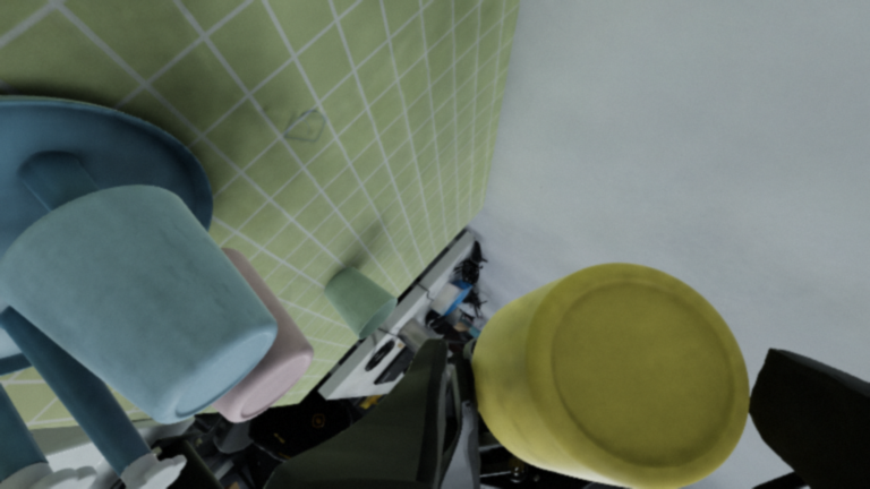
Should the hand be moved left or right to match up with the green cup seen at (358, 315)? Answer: Left
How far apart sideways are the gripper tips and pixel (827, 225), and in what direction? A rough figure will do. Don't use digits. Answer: Thirty-three centimetres right
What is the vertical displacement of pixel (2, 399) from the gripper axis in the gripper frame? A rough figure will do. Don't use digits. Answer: Three centimetres down
